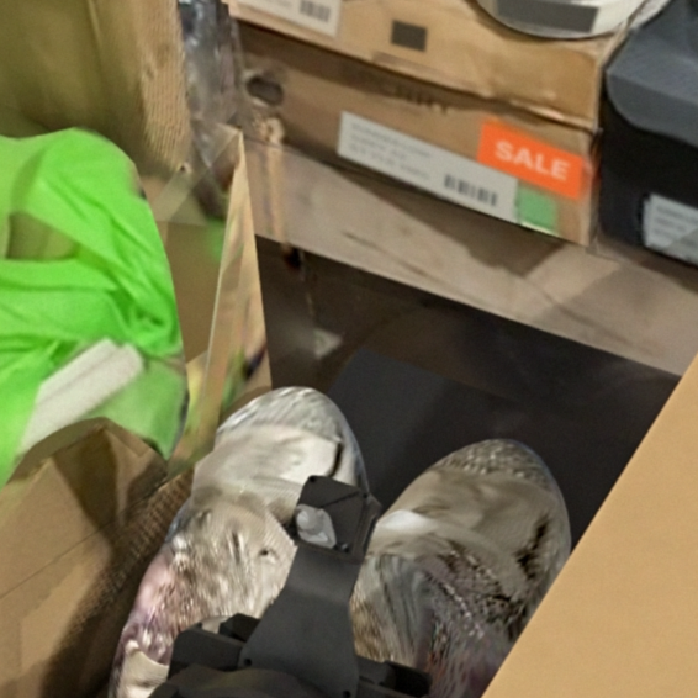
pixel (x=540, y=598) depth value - 4 ft
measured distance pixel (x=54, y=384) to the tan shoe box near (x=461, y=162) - 1 ft
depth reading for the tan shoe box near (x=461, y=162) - 4 ft
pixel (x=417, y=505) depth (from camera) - 4 ft
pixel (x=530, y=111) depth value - 4 ft
